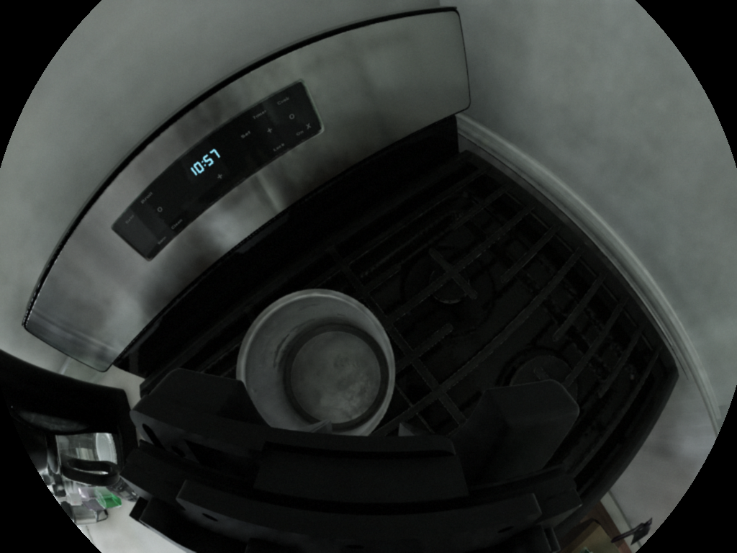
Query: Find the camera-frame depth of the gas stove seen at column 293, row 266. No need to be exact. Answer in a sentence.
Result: In camera coordinates, the gas stove seen at column 293, row 266 has a depth of 37 centimeters.
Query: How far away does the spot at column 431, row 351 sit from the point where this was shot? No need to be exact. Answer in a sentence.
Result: The spot at column 431, row 351 is at a depth of 34 centimeters.
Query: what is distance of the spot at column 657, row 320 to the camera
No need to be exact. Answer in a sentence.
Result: The distance between the lens and the spot at column 657, row 320 is 26 centimeters.
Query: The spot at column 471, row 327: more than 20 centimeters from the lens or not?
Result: yes
